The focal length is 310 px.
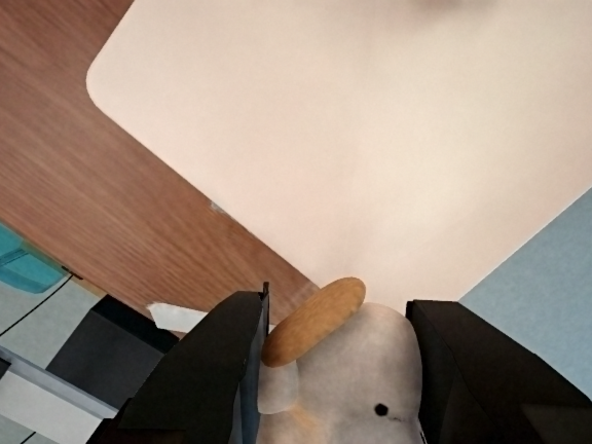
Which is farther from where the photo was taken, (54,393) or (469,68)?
(54,393)

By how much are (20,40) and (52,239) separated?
12.6 cm

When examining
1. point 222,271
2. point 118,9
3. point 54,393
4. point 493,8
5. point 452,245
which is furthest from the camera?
point 54,393

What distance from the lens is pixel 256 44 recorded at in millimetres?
93

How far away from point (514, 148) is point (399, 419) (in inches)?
3.66

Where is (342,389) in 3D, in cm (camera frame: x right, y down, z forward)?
(1.0, 3.6, 6.6)

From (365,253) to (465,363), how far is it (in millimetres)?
65

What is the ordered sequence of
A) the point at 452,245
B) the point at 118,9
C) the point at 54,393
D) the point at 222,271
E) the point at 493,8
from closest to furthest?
the point at 493,8 < the point at 452,245 < the point at 118,9 < the point at 222,271 < the point at 54,393

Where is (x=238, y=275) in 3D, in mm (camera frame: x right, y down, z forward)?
(-42, 40, 233)

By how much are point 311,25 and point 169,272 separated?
0.649ft

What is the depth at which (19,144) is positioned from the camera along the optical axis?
206mm

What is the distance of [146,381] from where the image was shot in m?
0.049

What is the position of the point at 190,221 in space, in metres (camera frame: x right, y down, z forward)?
(-0.074, 0.000, 0.220)

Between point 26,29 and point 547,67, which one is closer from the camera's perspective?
point 547,67

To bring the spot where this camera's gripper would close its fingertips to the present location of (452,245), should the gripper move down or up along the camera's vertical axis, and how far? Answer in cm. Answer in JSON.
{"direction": "up", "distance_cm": 2.0}

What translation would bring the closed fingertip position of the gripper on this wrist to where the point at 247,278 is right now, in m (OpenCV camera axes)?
(-0.047, 0.014, 0.150)

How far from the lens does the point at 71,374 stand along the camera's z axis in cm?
57.8

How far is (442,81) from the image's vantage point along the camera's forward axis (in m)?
0.096

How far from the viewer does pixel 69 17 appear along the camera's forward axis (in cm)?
18.3

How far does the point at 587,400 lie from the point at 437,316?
2.6 cm

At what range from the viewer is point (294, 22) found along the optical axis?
0.091m

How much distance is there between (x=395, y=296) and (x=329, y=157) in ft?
0.199

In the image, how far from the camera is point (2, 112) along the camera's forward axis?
200mm

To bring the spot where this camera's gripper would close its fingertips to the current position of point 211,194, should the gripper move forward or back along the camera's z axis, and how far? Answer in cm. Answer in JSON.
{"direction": "forward", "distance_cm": 2.5}

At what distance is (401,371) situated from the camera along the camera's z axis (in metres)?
0.065

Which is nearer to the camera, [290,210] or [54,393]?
[290,210]

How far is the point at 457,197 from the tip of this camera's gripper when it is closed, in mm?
64
